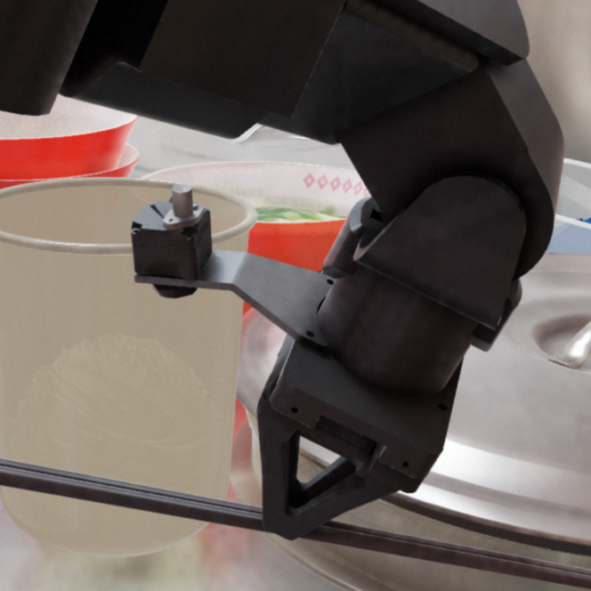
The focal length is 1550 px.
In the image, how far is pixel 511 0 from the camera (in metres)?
0.534

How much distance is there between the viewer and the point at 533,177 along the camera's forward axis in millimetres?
520

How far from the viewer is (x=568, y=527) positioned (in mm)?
646

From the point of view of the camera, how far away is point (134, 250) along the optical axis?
587 millimetres

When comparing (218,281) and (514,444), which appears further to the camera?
(514,444)

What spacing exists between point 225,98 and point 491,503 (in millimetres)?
323

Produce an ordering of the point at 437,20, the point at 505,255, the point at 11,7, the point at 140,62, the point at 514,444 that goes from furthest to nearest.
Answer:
the point at 514,444
the point at 505,255
the point at 437,20
the point at 140,62
the point at 11,7

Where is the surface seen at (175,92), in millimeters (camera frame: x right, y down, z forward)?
(-28, -48, 370)

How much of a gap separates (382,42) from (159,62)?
0.369ft

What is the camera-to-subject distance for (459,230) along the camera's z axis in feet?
1.726

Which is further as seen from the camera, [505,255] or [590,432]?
[590,432]

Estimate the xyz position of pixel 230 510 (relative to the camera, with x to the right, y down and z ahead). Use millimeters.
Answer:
(-28, 91, 652)

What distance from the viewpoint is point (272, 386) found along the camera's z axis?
585mm

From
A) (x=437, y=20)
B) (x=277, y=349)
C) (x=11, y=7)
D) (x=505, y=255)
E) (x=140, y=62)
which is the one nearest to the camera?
(x=11, y=7)

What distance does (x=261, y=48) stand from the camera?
0.375m

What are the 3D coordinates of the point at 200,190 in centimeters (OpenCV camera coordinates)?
(-4.6, -5.1, 76.3)

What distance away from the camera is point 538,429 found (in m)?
0.712

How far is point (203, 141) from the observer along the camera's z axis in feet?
4.420

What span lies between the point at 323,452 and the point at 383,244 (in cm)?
19.6

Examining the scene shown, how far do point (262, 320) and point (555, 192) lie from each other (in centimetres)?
35.7

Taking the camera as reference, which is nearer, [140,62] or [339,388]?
[140,62]

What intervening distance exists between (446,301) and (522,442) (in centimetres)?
17.7

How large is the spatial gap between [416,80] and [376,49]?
0.043 m
